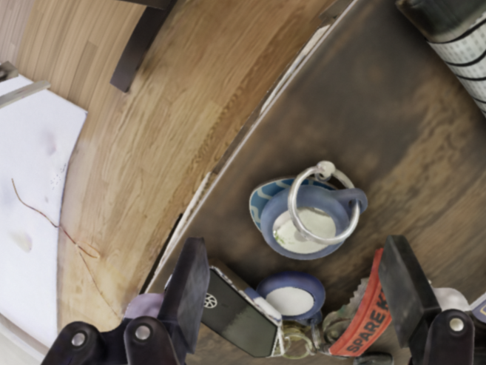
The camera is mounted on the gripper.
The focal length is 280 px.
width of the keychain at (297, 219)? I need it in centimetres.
~4.4 cm.

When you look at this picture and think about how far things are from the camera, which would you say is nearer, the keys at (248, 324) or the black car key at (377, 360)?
The keys.

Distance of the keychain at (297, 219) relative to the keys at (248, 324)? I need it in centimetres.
~7.5 cm.

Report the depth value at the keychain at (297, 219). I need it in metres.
~0.096 m.

